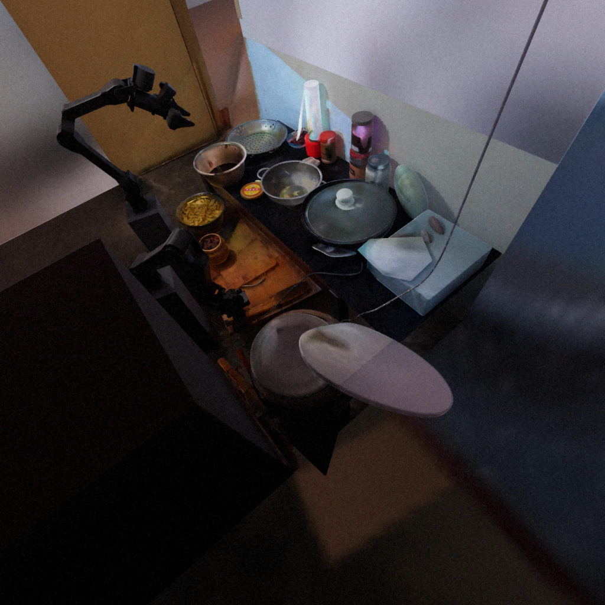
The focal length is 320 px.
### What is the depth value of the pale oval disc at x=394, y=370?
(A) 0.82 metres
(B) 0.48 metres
A

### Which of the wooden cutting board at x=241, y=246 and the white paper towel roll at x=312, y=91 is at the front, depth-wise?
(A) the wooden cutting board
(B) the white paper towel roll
B

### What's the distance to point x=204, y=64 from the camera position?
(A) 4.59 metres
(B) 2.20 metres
B

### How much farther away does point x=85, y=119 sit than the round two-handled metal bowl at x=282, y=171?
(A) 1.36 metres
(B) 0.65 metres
B

